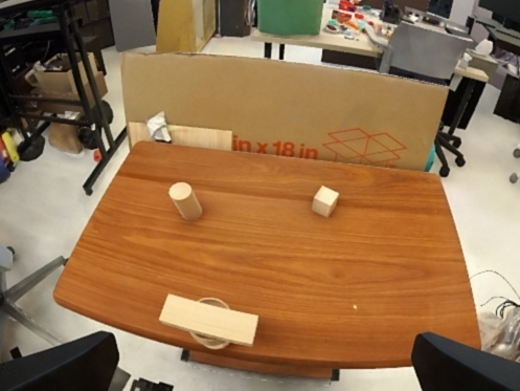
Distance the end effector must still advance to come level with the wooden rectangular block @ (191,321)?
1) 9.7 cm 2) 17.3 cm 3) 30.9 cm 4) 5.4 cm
2) 17.3 cm
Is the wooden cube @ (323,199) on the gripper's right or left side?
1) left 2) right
2) right
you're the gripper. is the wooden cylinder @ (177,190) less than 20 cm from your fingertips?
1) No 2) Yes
1) No
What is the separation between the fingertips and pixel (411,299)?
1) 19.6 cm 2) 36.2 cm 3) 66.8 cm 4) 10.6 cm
2) 36.2 cm
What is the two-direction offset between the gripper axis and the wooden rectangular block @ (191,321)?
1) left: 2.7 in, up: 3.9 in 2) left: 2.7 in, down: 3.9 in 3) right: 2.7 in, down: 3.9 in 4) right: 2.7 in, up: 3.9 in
2) left: 2.7 in, down: 3.9 in
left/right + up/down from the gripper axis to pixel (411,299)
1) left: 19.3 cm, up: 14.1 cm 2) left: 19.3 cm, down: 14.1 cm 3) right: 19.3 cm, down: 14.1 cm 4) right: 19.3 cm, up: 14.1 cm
3) right: 19.3 cm, down: 14.1 cm
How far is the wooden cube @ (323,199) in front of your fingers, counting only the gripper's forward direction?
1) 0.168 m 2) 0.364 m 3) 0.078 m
2) 0.364 m
